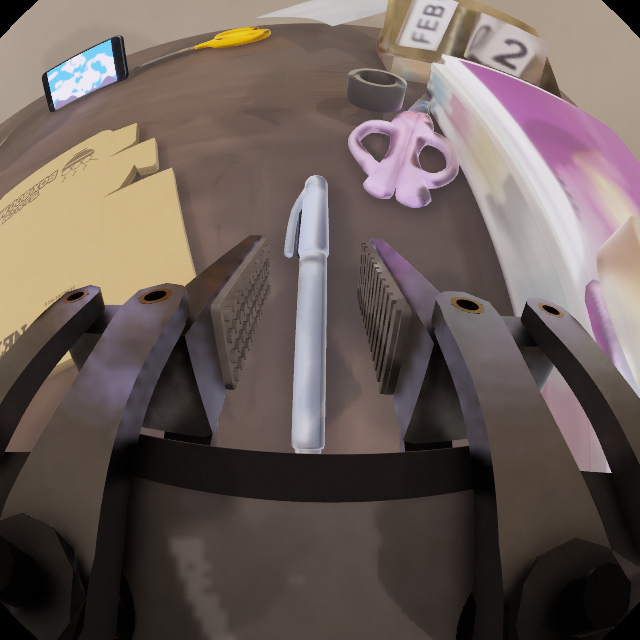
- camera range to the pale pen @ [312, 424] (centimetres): 9.8
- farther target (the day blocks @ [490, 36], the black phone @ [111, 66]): black phone
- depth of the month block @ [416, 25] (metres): 0.174
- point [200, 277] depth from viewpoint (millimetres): 63
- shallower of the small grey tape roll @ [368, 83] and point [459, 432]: point [459, 432]
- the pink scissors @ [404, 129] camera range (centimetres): 16.5
